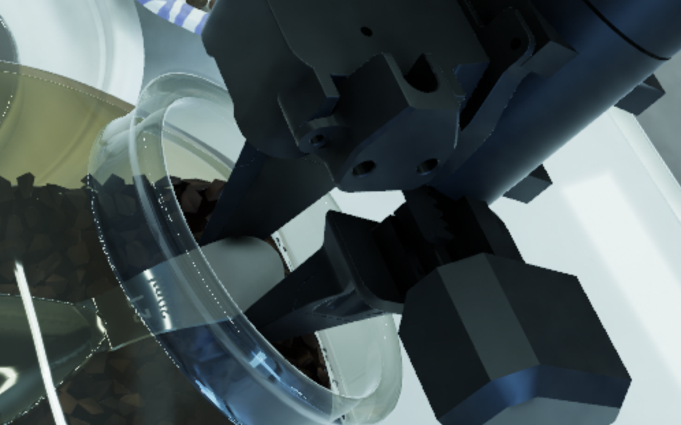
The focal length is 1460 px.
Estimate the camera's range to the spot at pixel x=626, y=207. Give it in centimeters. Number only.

64.1

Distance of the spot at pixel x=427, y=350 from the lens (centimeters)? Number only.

36.3

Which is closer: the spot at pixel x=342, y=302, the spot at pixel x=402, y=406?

spot at pixel x=342, y=302

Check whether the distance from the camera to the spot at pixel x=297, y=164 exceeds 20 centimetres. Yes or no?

Yes

